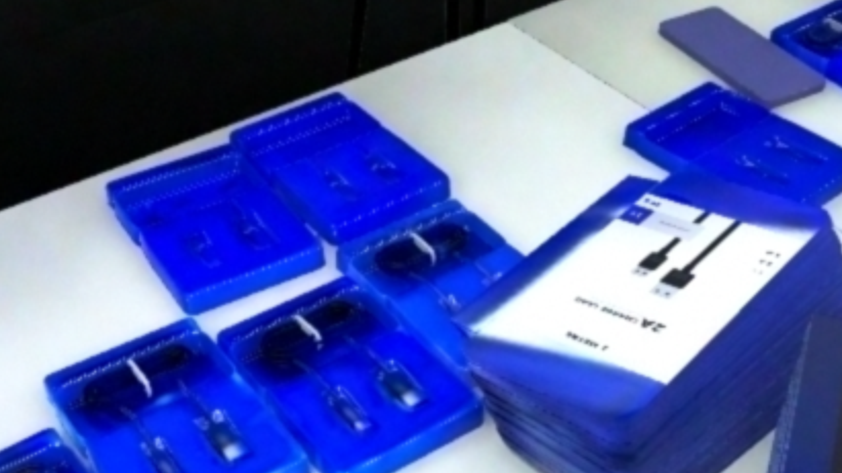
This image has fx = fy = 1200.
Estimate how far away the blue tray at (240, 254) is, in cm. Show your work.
Physical size ≈ 10.1 cm
Edges: (143, 252), (282, 200)
Size in pixels = √((282 - 143)² + (252 - 200)²) = 148 px
Distance = focal length × physical size / size in pixels = 1200 × 10.1 / 148 = 81.9 cm
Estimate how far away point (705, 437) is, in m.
0.645
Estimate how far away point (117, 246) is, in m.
0.819
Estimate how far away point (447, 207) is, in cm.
82.1
